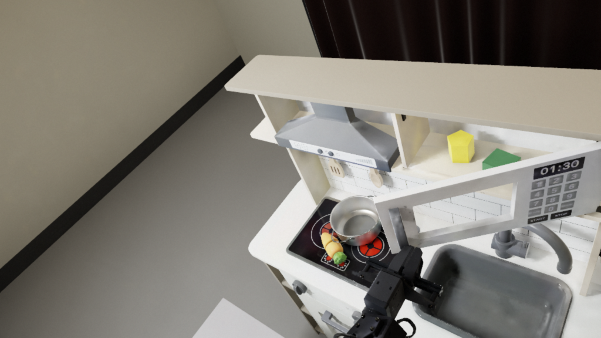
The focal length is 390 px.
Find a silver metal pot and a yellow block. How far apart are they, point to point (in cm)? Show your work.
Silver metal pot: at (364, 220), depth: about 94.6 cm
Yellow block: at (462, 148), depth: about 61.2 cm
Difference in the image plane: about 18.7 cm
Depth difference = 94.6 - 61.2 = 33.4 cm
Total distance = sqrt(difference in the image plane^2 + depth difference^2) = sqrt(18.7^2 + 33.4^2) = 38.3 cm
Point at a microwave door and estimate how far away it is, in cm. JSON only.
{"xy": [501, 191], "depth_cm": 48.7}
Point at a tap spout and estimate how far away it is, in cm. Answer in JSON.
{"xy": [563, 253], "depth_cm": 62.9}
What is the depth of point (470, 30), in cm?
131.3
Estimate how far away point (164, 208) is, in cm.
218.4
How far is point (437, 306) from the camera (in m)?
0.808
